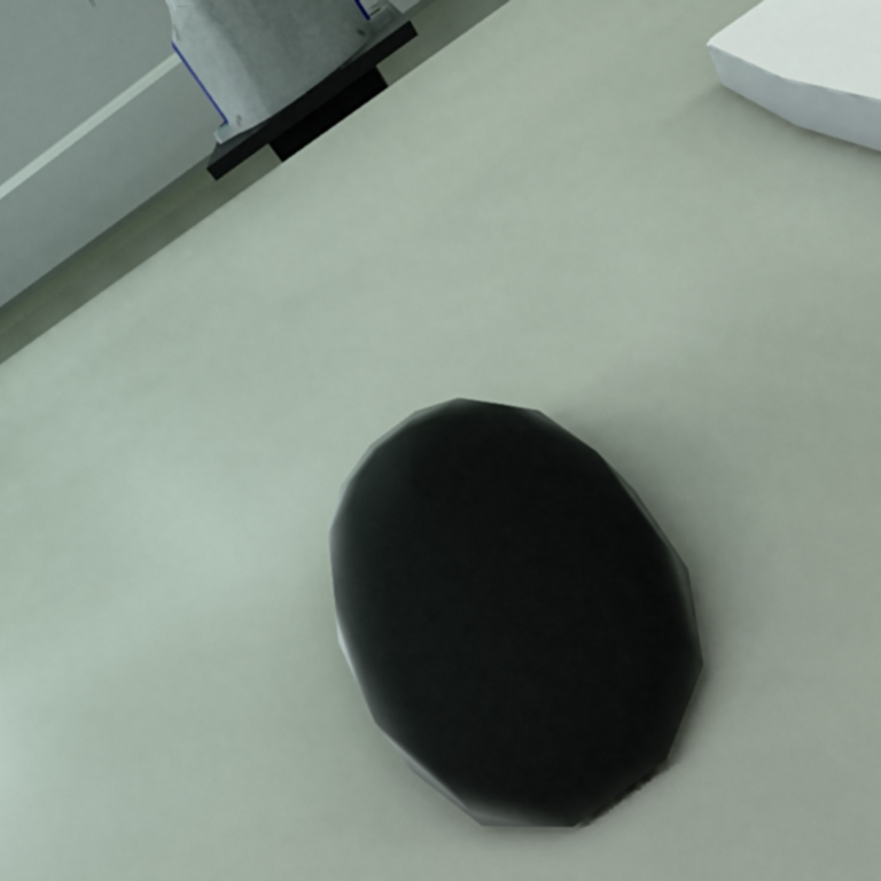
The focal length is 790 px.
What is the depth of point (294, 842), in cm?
13.3
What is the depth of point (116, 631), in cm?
21.5
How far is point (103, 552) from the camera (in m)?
0.255
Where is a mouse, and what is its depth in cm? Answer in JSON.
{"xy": [497, 589], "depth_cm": 10.8}
